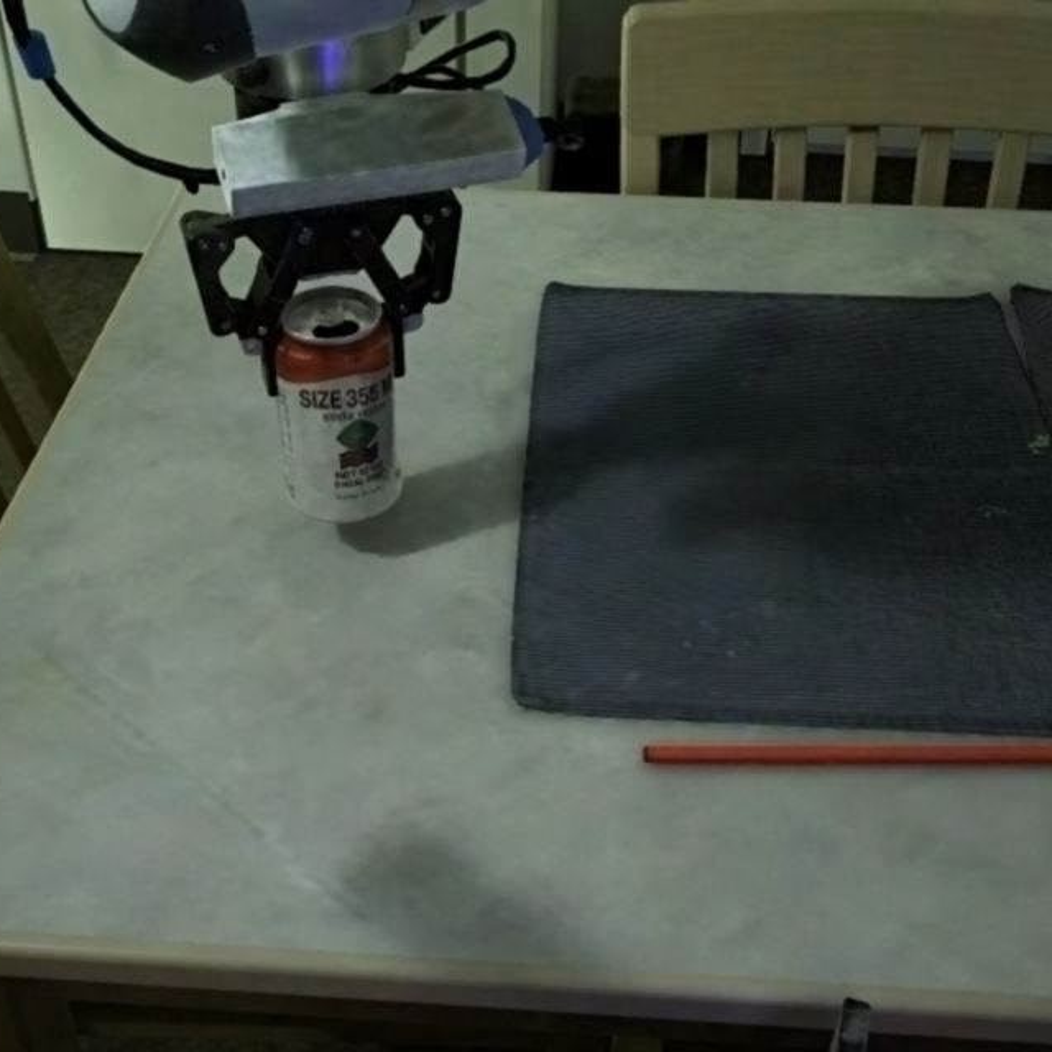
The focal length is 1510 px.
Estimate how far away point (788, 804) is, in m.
0.726
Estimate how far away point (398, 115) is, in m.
0.661
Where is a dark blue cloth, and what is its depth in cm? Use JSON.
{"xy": [829, 515], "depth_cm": 89.9}
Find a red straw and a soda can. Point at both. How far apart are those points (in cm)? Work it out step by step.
Red straw: pixel (656, 752), depth ≈ 74.1 cm
Soda can: pixel (318, 396), depth ≈ 79.1 cm
Offset across the image ≈ 24.8 cm
Depth offset = 79.1 - 74.1 = 5.0 cm
Total distance = √(offset across the image² + depth offset²) = √(24.8² + 5.0²) = 25.3 cm
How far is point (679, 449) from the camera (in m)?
0.950
